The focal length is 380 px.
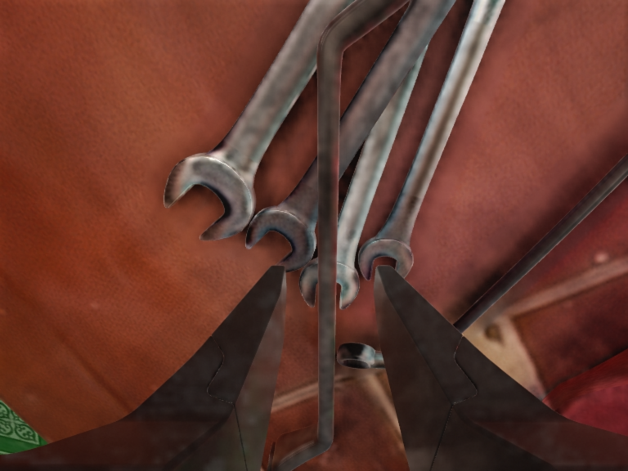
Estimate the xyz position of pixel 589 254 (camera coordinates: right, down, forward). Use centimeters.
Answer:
(9.8, 0.7, 13.6)

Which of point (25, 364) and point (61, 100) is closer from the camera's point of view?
point (61, 100)

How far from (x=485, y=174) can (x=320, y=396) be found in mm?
99

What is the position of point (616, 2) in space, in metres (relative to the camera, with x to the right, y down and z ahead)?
(0.086, -0.066, 0.107)

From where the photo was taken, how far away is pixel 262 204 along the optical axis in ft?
0.444

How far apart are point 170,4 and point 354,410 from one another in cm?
16.8

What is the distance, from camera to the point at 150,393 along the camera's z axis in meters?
0.172

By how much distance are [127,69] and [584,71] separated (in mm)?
141

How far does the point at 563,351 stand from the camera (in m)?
0.151

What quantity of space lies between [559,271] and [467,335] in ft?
0.135

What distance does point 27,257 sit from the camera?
0.489 ft

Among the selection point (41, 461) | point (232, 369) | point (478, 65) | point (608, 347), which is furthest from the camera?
point (608, 347)

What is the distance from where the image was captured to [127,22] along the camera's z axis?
0.116 meters

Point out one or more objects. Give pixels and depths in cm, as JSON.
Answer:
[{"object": "large combination wrench", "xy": [239, 167], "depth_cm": 12.5}, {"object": "small combination wrench", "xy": [474, 29], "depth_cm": 10.8}, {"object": "dark offset ring wrench", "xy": [337, 29], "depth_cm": 9.3}, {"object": "dark combination wrench", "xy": [419, 35], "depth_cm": 10.5}]

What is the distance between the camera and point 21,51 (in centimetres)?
12.1

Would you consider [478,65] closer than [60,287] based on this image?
Yes

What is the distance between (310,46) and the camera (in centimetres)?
11.0

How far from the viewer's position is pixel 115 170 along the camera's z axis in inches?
5.27
